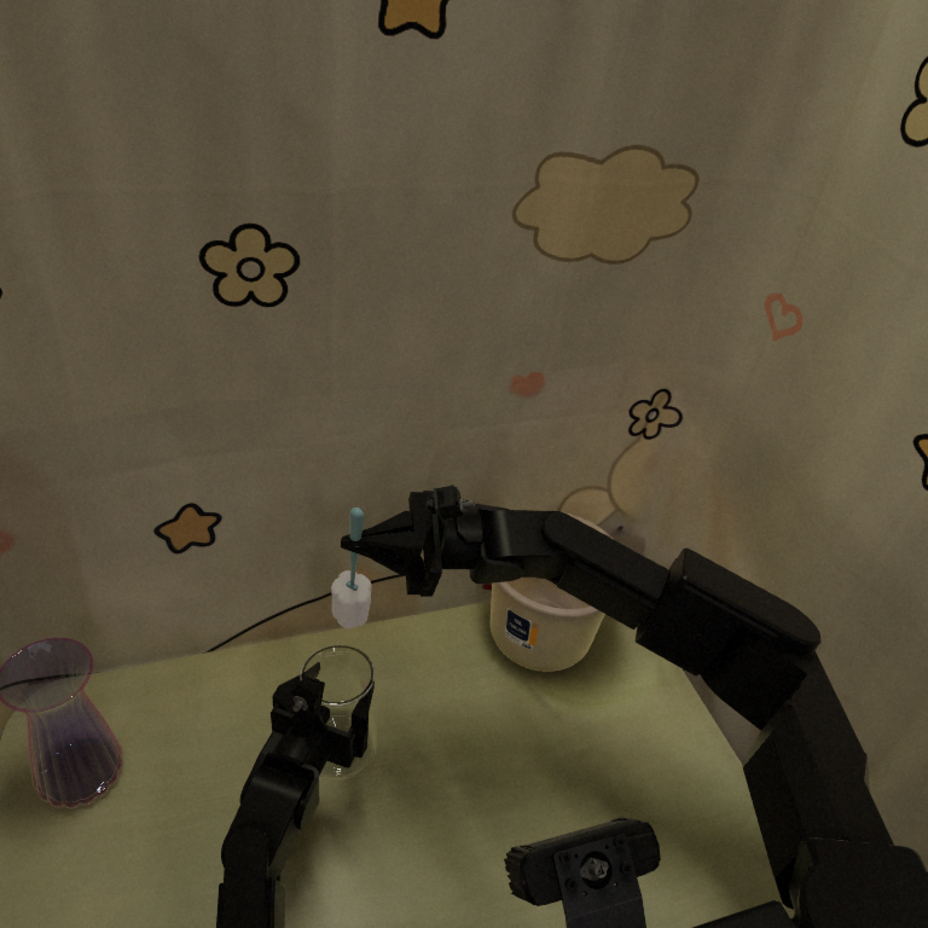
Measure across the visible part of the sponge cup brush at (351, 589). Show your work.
True size: about 4.7 cm
Opposite edges: (331, 589), (370, 589)
Size in the image = 370 - 331 = 39 px
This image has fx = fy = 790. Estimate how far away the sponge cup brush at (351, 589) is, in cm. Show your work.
Distance = focal length * true size / size in the image = 790 * 4.7 / 39 = 95.2 cm
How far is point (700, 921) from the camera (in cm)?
98.6
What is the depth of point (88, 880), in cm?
95.4
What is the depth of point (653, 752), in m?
1.16
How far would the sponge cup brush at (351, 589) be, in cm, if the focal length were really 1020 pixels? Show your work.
Distance = focal length * true size / size in the image = 1020 * 4.7 / 39 = 122.9 cm
